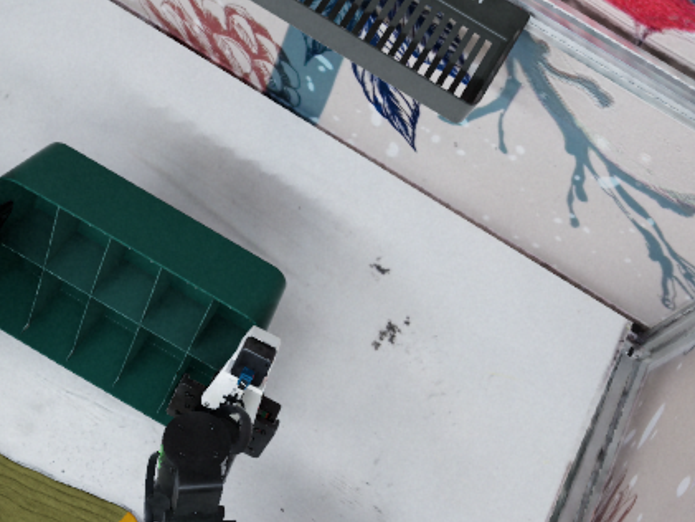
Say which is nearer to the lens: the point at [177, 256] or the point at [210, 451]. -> Checking the point at [177, 256] against the point at [210, 451], the one with less depth is the point at [210, 451].
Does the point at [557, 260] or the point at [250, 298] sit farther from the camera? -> Ranking the point at [557, 260] and the point at [250, 298] by depth, the farther comes out as the point at [557, 260].
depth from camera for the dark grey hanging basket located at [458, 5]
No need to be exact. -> The estimated depth of the dark grey hanging basket located at [458, 5] from the camera is 96 cm.
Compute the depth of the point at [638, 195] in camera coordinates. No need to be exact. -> The image puts the point at [638, 195] at a depth of 113 cm.
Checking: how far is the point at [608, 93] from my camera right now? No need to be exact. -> The distance between the lens and the point at [608, 93] is 102 cm.
